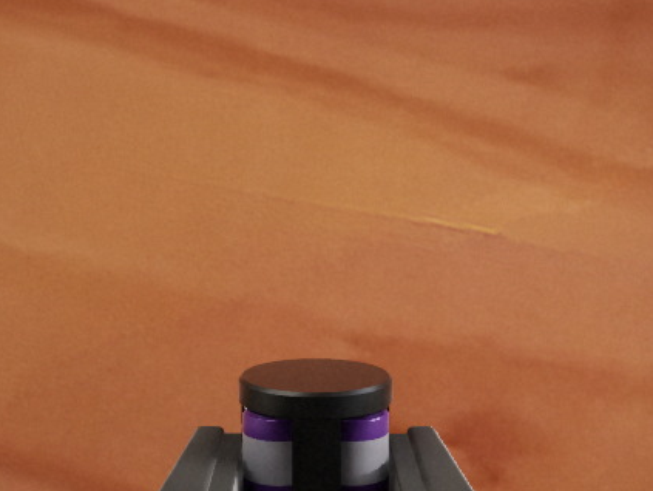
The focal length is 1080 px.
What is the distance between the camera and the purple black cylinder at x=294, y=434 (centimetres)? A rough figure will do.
14 cm.
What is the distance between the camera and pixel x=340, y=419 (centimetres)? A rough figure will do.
14 cm.
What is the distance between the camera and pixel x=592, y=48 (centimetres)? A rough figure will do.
23 cm.
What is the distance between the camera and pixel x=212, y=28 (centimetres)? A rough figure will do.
24 cm.
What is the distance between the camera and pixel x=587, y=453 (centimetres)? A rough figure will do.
24 cm.
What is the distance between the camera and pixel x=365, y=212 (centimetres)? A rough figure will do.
24 cm.
